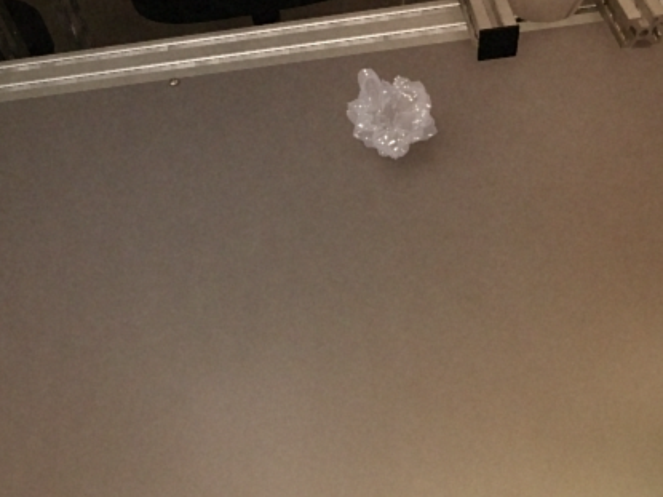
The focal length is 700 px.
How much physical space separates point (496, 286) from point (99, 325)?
0.827ft

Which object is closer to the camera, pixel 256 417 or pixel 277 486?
pixel 277 486

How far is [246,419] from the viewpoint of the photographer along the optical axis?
39.3 centimetres

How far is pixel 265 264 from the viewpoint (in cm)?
46.1

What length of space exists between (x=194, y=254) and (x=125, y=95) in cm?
19.9

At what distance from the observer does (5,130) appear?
1.895 feet

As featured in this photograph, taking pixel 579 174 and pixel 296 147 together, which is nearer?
pixel 579 174

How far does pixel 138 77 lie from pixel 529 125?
33.6cm

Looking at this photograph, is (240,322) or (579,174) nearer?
(240,322)

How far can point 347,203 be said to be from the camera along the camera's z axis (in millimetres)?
487

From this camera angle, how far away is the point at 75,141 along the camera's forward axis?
0.559 m

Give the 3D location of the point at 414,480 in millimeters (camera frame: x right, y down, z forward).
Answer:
(43, 120, 364)

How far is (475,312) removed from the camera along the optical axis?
42.3cm

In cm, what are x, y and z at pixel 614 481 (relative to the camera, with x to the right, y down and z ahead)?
(14.0, 11.6, 35.5)

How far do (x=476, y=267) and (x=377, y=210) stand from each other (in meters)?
0.080

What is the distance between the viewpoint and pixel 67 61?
25.44 inches

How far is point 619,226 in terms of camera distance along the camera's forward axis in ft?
1.484
